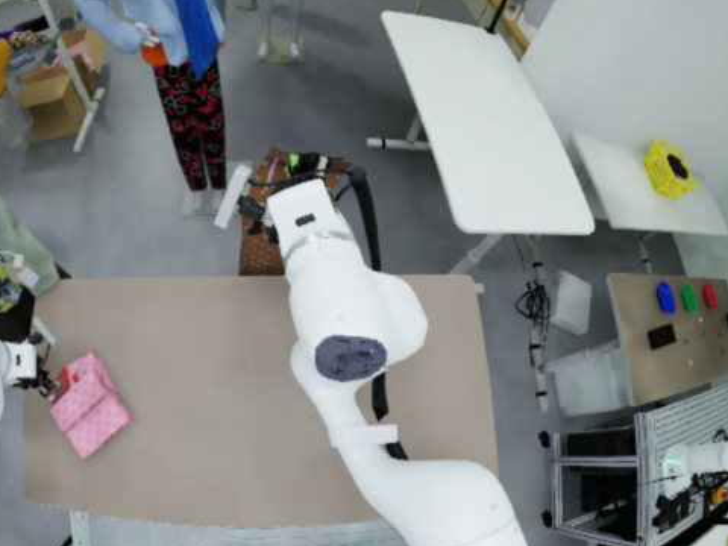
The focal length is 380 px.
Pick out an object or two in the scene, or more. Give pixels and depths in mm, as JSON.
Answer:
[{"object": "workstation", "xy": [604, 470], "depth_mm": 1345}, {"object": "white desk", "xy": [504, 188], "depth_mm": 1191}]

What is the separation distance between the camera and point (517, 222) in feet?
3.764

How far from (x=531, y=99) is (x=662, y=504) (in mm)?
1729

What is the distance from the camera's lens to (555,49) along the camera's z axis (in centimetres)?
127.7

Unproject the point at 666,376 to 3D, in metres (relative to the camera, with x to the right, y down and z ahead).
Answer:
(1.250, 0.404, 1.199)

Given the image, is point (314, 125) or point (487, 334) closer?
point (487, 334)

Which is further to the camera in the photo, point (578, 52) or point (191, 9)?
point (578, 52)

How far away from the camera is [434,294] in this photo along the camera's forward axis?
98.5 centimetres

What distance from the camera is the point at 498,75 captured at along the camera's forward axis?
146.9 centimetres

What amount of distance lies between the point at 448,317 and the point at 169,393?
2.312 ft

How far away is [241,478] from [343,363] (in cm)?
58.0

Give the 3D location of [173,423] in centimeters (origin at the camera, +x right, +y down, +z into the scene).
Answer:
(-42.0, 33.7, 73.7)

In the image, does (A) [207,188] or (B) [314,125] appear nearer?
(A) [207,188]

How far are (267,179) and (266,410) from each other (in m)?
0.497

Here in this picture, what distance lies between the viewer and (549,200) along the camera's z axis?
1.219 metres

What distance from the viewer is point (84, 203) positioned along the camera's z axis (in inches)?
70.42

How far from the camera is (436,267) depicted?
2.051 m

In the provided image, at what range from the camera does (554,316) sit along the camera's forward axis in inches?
79.03
